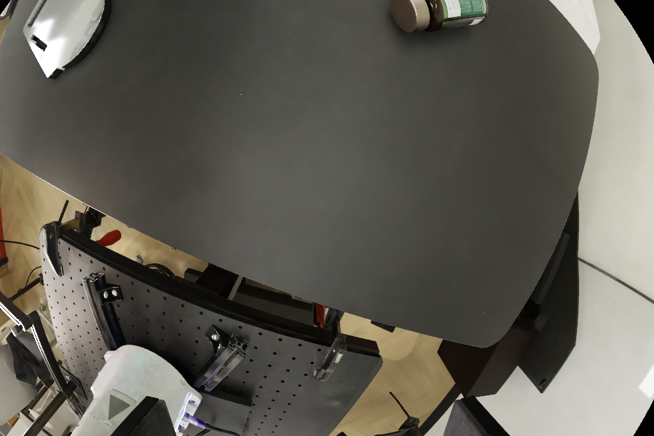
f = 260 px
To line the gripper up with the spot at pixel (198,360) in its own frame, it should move 187 mm left and 163 mm down.
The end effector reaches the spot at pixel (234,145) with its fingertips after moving 90 mm left, 152 mm up and 219 mm forward.
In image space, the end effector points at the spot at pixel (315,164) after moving up.
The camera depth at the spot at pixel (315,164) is 294 mm.
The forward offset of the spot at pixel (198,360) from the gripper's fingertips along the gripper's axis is 291 mm.
